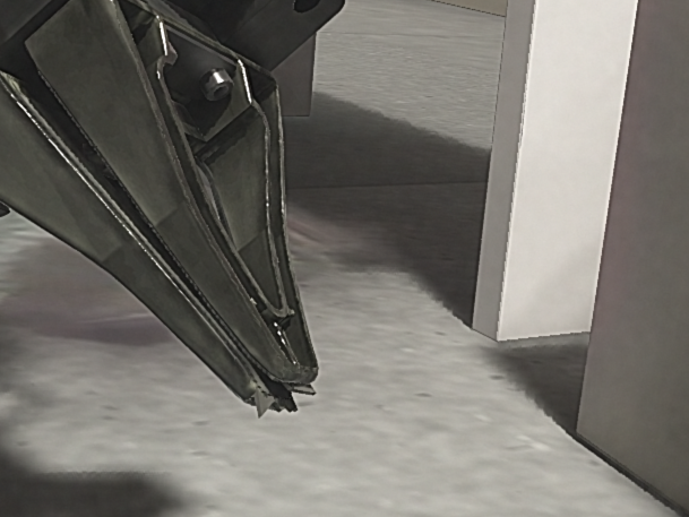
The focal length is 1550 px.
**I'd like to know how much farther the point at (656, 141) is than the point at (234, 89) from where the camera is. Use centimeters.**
13.3

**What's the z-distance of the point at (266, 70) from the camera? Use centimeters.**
32.9

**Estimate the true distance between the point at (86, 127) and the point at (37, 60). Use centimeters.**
1.5

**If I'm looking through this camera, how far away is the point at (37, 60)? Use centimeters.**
28.2

